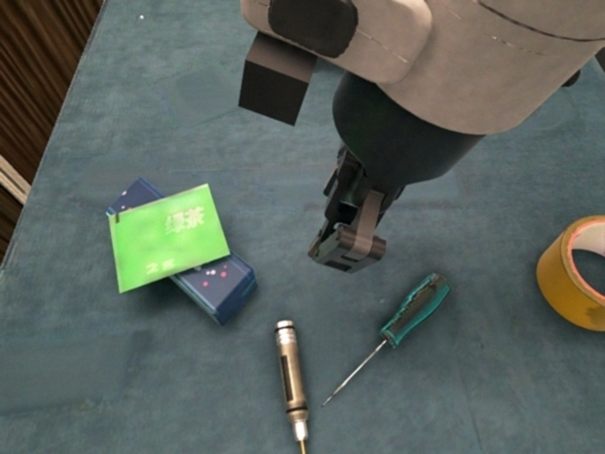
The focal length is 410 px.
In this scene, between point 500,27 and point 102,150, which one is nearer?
point 500,27

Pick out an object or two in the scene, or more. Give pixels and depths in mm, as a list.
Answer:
- bronze-grey screwdriver [291, 399]: 321 mm
- green packet [161, 252]: 359 mm
- yellow tape roll [557, 269]: 345 mm

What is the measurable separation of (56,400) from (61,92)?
95.8cm

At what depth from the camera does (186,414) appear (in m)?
0.33

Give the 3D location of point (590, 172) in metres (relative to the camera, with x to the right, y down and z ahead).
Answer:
(0.313, -0.060, 0.442)

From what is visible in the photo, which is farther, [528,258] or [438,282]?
[528,258]

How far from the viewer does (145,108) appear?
0.52 m

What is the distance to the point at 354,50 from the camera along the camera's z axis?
148 mm

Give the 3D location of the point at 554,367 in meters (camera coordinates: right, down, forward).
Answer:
(0.212, 0.118, 0.342)

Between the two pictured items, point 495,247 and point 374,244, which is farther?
point 495,247

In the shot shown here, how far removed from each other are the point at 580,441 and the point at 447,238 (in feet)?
0.63

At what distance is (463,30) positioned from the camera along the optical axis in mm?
125

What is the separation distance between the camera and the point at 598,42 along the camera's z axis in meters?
0.13

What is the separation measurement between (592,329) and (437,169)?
0.28 m

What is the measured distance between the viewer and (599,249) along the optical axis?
388 millimetres

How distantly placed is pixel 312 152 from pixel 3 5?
2.726 feet

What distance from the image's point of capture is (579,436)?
0.32 metres

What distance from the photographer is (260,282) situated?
391 mm
